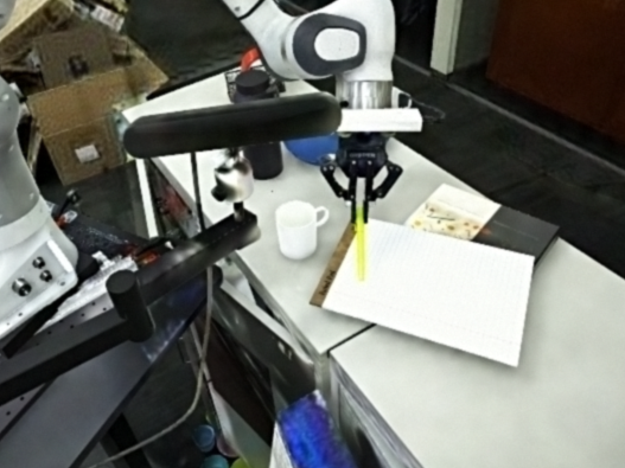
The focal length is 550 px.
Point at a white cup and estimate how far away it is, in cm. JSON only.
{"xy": [301, 230], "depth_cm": 93.4}
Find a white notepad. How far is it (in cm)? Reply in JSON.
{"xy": [471, 305], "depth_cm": 81.9}
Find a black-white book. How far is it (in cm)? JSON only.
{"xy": [482, 224], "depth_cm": 95.0}
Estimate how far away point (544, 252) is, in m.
0.89
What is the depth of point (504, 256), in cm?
88.2
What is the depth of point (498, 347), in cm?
75.9
